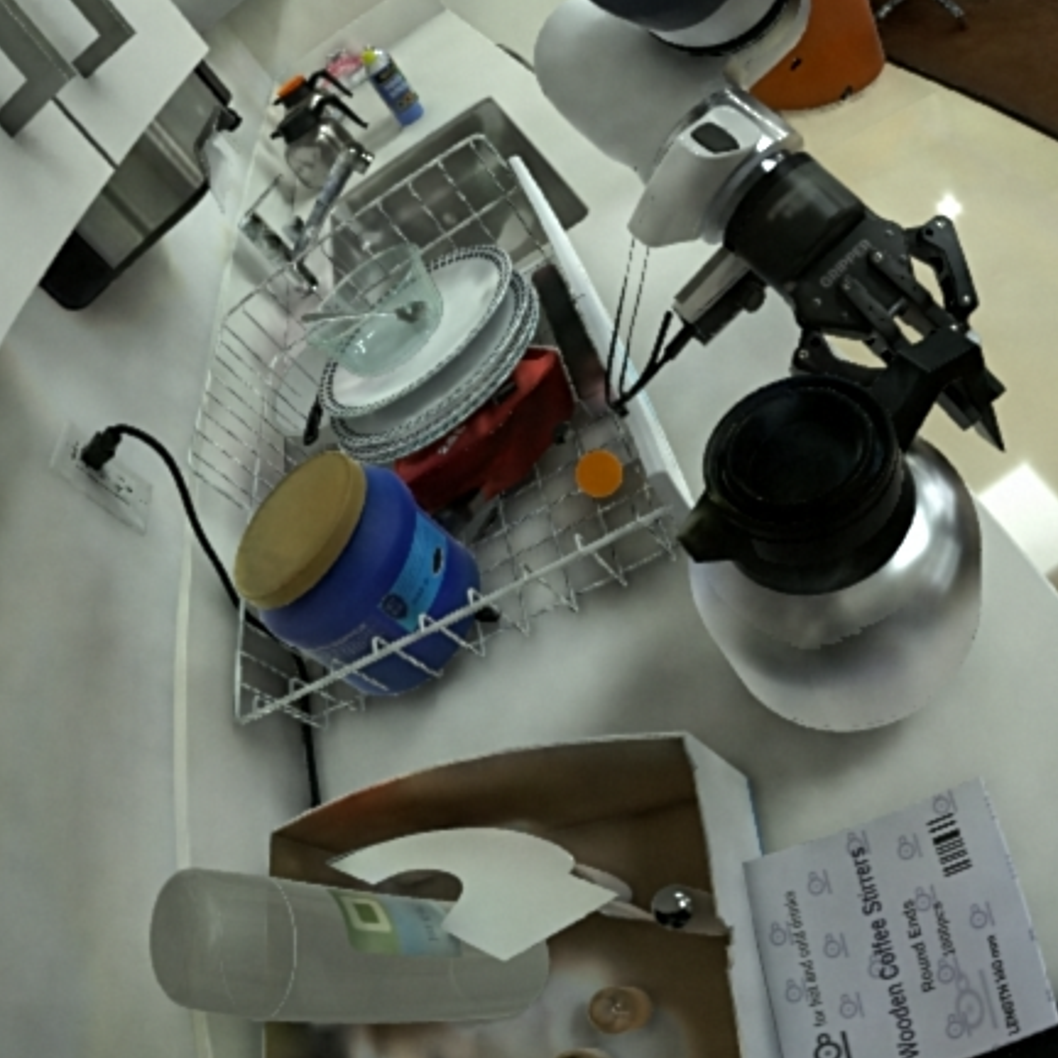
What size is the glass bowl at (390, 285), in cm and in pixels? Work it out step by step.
Physical span ~ 13.6 cm
Opposite edges: (335, 361), (426, 269)
Span in the image = sqrt((426 - 335)**2 + (361 - 269)**2) = 129 px
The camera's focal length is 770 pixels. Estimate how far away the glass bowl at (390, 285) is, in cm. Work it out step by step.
Depth = focal length * physical span / span in the image = 770 * 13.6 / 129 = 81.2 cm
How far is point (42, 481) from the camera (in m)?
0.542
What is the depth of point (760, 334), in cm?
70.6
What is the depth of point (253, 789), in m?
0.570
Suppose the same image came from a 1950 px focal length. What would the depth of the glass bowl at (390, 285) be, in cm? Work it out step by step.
Depth = focal length * physical span / span in the image = 1950 * 13.6 / 129 = 205.6 cm
